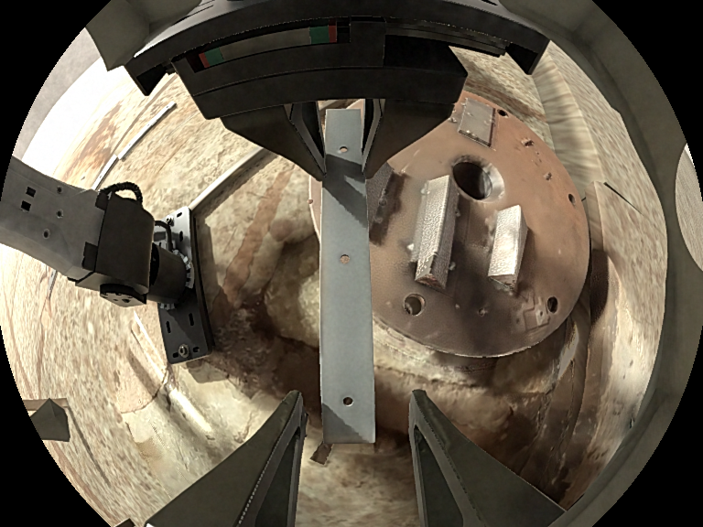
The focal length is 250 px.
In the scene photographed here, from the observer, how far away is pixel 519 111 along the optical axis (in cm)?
35.3

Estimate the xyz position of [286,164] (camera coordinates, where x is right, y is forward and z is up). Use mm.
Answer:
(-91, 315, 138)

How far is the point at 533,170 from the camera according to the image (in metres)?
0.216

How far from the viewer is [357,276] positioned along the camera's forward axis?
10.5cm

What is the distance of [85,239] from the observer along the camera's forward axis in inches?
3.85

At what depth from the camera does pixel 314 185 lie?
0.212 meters

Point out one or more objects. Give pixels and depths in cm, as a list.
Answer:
- silver perforated strip (348, 235): 11.0 cm

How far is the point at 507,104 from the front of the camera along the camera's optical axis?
0.357 metres

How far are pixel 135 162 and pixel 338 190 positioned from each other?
0.534 meters

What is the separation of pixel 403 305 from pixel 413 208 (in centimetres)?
8.3

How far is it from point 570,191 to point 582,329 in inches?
6.92

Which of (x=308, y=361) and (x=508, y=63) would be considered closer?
(x=308, y=361)

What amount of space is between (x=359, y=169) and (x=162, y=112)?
59.7 centimetres

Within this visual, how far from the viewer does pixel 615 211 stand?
0.183 meters

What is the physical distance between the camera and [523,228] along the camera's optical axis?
7.19 inches

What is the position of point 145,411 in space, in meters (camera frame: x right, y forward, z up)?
(-0.301, 0.221, -0.216)

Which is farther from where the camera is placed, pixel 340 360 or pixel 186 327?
pixel 186 327

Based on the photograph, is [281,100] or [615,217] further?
[615,217]
